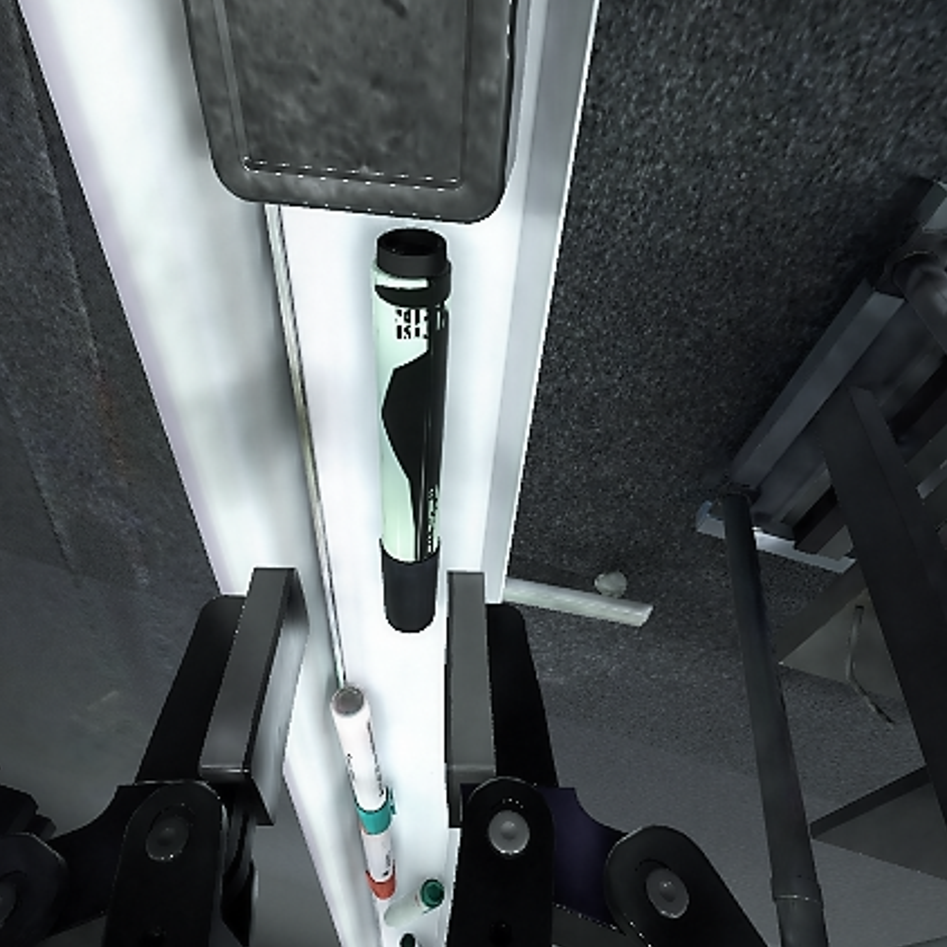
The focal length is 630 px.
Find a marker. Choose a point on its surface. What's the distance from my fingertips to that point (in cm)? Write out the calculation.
Where the fingertips would meet: pixel (372, 598), depth ≈ 12.2 cm
Marker: pixel (411, 510), depth ≈ 17.3 cm
Ahead = object depth − fingertip depth = 17.3 − 12.2 = 5.1 cm
Right of the fingertips ≈ 0.5 cm
Down from the fingertips ≈ -1.3 cm
Total distance = √(ahead² + right² + down²) = √(5.1² + 0.5² + (-1.3)²) = 5.3 cm
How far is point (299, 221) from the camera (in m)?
0.14
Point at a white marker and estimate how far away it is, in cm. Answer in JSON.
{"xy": [346, 705], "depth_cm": 27.5}
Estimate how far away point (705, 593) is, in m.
1.34
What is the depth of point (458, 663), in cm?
9.9
